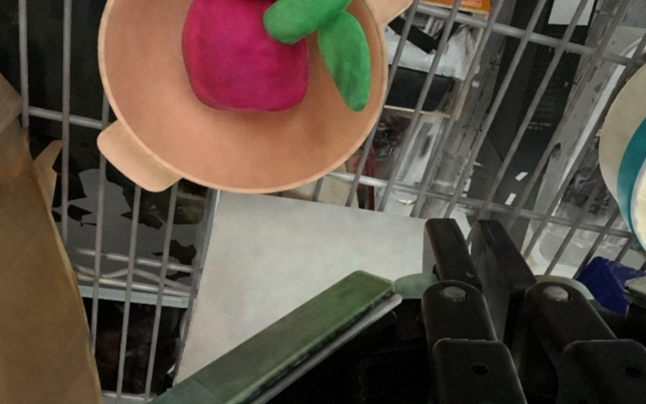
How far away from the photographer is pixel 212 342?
0.891 ft

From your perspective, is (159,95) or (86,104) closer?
(159,95)

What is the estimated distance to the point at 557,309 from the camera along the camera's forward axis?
116 mm

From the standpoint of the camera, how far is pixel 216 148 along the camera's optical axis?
31.4 centimetres

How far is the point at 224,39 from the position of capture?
0.26 metres

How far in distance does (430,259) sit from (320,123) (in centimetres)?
17.0

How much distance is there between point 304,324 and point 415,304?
0.03 meters

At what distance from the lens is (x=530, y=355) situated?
0.12 meters

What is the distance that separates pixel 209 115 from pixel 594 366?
255 mm

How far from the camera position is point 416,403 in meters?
0.12

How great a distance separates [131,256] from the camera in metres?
0.39

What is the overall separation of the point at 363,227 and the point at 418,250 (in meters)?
0.03

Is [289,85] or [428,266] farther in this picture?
[289,85]

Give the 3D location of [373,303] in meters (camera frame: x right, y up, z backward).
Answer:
(0.009, -0.018, -0.113)

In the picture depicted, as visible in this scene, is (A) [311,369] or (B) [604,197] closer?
(A) [311,369]

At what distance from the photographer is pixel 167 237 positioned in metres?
0.38

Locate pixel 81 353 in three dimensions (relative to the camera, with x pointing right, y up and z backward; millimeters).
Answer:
(-160, -101, -423)

